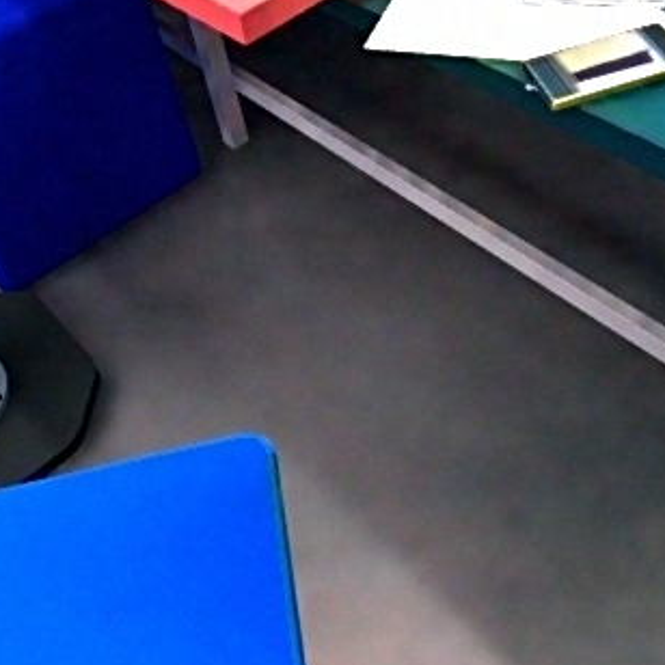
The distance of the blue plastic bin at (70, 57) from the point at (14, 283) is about 0.44 m.
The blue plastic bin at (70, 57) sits 1.44 m from the camera.
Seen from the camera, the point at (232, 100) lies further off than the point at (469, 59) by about 1.06 m.
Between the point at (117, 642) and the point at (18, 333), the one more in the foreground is the point at (117, 642).
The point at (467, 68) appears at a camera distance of 0.71 m.
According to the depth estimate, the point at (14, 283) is 1.63 m from the camera.
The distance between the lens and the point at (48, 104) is 1.47 m.
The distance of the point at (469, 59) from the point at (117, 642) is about 0.57 m.
